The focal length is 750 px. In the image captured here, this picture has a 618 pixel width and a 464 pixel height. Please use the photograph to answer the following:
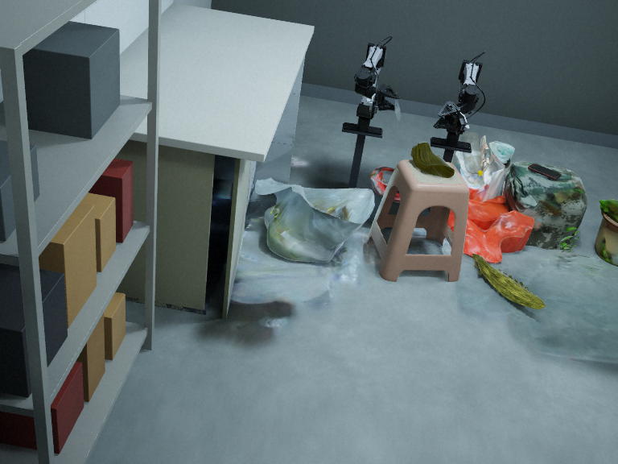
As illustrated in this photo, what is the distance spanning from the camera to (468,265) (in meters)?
3.685

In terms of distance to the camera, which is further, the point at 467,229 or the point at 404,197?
the point at 467,229

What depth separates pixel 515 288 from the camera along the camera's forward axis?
134.65 inches

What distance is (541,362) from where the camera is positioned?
10.284ft

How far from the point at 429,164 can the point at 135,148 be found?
1.327m

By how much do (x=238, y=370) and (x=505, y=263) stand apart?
1565 millimetres

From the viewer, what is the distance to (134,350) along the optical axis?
2727 millimetres

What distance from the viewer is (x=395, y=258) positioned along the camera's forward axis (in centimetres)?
343.0

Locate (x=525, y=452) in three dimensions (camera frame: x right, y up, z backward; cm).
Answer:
(77.7, -79.2, -270.5)

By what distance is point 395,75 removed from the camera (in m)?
5.068

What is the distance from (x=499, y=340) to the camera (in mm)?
3225

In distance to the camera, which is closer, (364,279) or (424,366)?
(424,366)

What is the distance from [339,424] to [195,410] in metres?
0.514

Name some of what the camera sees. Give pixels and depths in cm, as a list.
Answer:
- curved olive green sheet (424, 155): 341.1 cm
- pink plastic stool (412, 194): 330.1 cm
- orange red plastic bag (499, 234): 375.2 cm
- large plastic bag (310, 238): 349.6 cm

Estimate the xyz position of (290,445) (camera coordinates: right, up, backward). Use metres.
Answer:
(-0.062, -0.736, -2.591)

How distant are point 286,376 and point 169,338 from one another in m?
0.493

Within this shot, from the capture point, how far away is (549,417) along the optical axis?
2.869 metres

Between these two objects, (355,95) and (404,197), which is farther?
(355,95)
